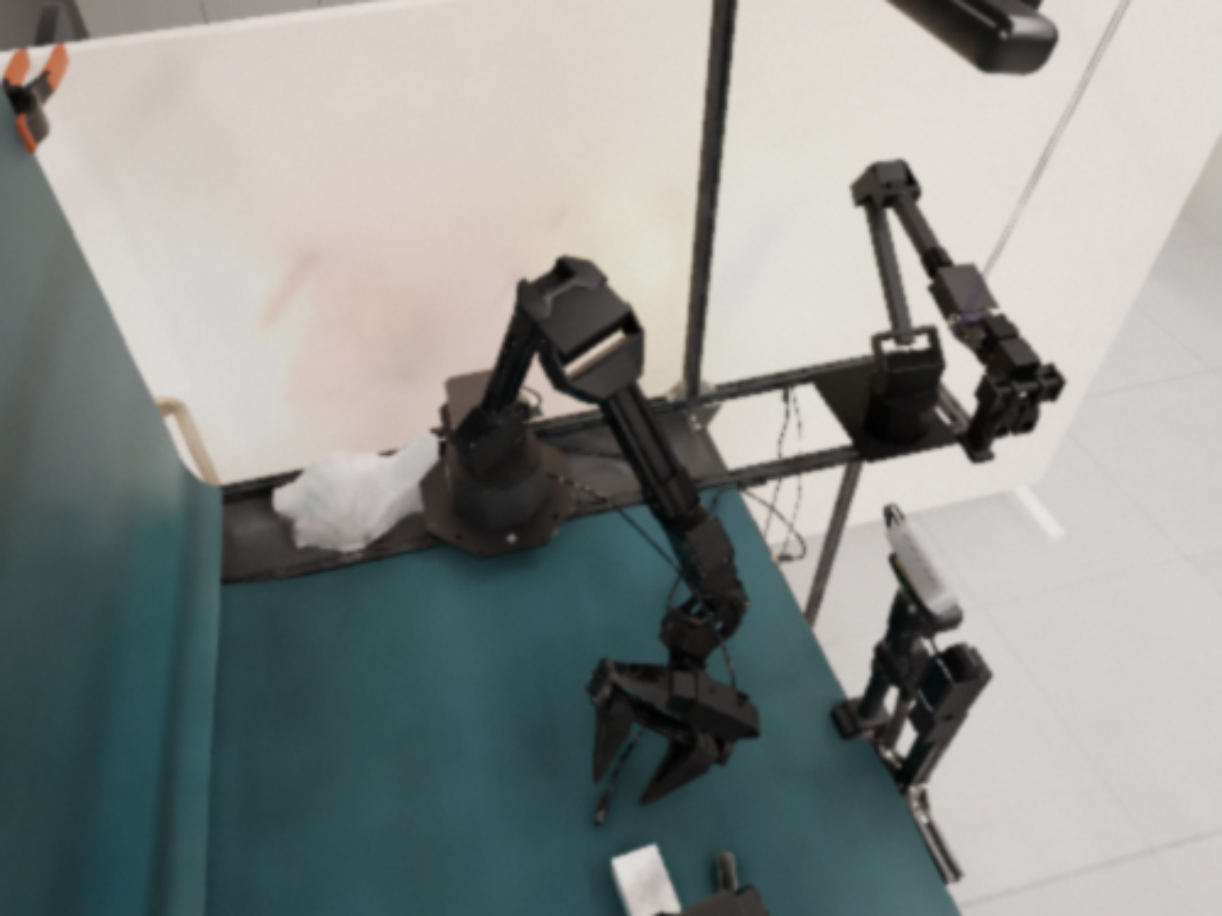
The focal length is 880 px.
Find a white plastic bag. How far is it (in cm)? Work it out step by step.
Position in the image: (383, 495)
Opposite edges: (352, 453), (369, 543)
Size in pixels = sqrt((369 - 352)^2 + (543 - 453)^2) = 92 px
Real size ≈ 12.1 cm
Depth = focal length * real size / size in pixels = 880 * 12.1 / 92 = 115.7 cm
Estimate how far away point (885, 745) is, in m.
0.93
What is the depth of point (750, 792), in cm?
90.2
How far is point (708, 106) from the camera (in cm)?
98.9
